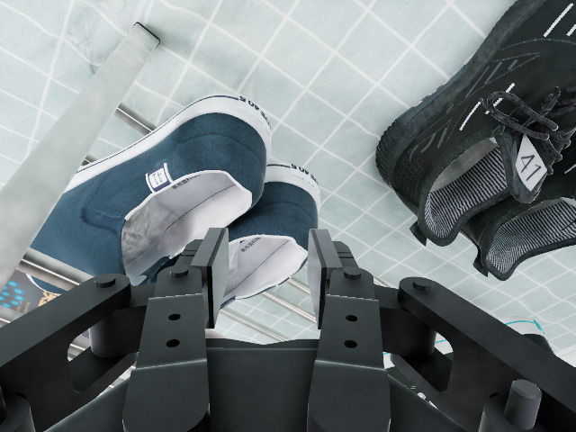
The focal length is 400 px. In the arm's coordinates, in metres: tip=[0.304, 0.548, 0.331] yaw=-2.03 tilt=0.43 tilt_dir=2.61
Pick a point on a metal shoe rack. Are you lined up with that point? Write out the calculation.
Metal shoe rack: at (40, 183)
Spot straight below the gripper: (283, 36)
Offset right in the image ≈ -0.105 m
Offset up in the image ≈ 0.000 m
Image right, in the arm's axes = (cos(yaw), sin(yaw)) = (cos(-2.03), sin(-2.03)) = (-0.443, -0.896)
Image up, in the arm's axes = (-sin(yaw), cos(yaw)) = (0.896, -0.443)
Move = offset right · image right + offset up · image up = -0.105 · (-0.443, -0.896) + 0.000 · (0.896, -0.443) = (0.047, 0.094) m
Target = tip + move = (0.304, 0.548) + (0.047, 0.094) = (0.351, 0.642) m
Length of the move = √(0.047² + 0.094²) = 0.105 m
Lined up (within 0.02 m)? 0.105 ≥ 0.02, so no
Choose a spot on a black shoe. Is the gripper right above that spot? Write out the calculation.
Black shoe: at (517, 71)
Spot straight below the gripper: (283, 36)
Offset right in the image ≈ 0.169 m
Offset up in the image ≈ 0.001 m
Image right, in the arm's axes = (cos(yaw), sin(yaw)) = (cos(-2.03), sin(-2.03)) = (-0.443, -0.896)
Image up, in the arm's axes = (-sin(yaw), cos(yaw)) = (0.896, -0.443)
Move = offset right · image right + offset up · image up = 0.169 · (-0.443, -0.896) + 0.001 · (0.896, -0.443) = (-0.074, -0.152) m
Target = tip + move = (0.304, 0.548) + (-0.074, -0.152) = (0.230, 0.396) m
Length of the move = √((-0.074)² + (-0.152)²) = 0.169 m
Lined up (within 0.02 m)? 0.169 ≥ 0.02, so no
